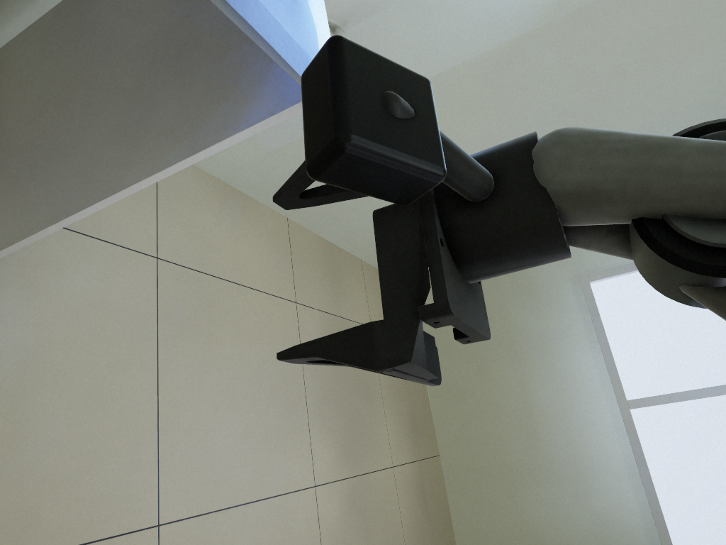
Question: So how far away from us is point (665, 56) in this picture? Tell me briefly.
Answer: The photo places point (665, 56) at a depth of 1.30 m.

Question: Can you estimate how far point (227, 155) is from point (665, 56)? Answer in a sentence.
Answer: A straight line from point (665, 56) to point (227, 155) would be 1.22 m long.

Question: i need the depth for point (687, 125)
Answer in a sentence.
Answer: The distance between the camera and point (687, 125) comes out to 1.65 m.

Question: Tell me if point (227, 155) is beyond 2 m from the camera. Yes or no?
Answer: no

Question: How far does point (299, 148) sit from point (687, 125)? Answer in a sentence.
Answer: Measured point to point, point (687, 125) and point (299, 148) are 1.29 m apart.

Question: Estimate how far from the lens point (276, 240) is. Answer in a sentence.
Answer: From the viewpoint of this photo, point (276, 240) is 1.74 m away.

